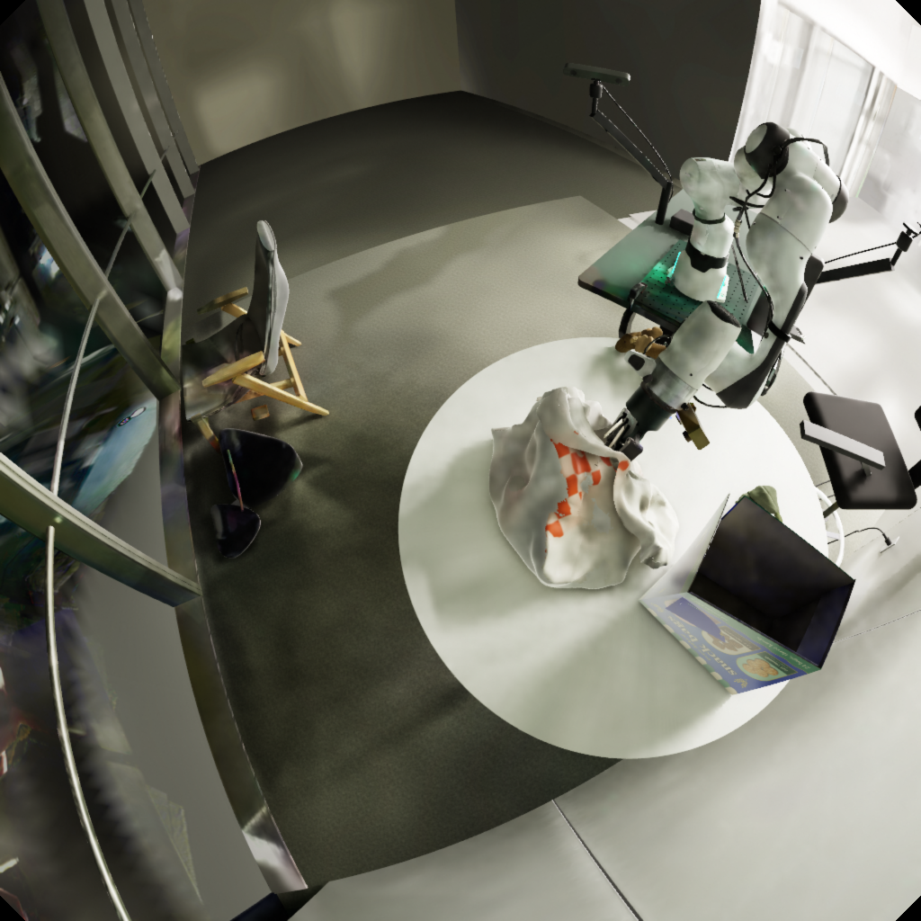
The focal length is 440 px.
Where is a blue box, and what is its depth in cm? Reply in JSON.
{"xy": [719, 597], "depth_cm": 65.9}
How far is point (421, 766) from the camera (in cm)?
140.3
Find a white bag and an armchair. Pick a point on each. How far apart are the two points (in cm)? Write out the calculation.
White bag: at (547, 519), depth ≈ 65.9 cm
Armchair: at (223, 370), depth ≈ 177.1 cm
Offset across the image ≈ 132.1 cm
Depth offset = 177.1 − 65.9 = 111.2 cm
Straight-line distance = √(offset across the image² + depth offset²) = √(132.1² + 111.2²) = 172.7 cm
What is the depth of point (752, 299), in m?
1.030
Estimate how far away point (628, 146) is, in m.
0.994
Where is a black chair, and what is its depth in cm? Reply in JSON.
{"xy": [881, 478], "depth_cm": 96.4}
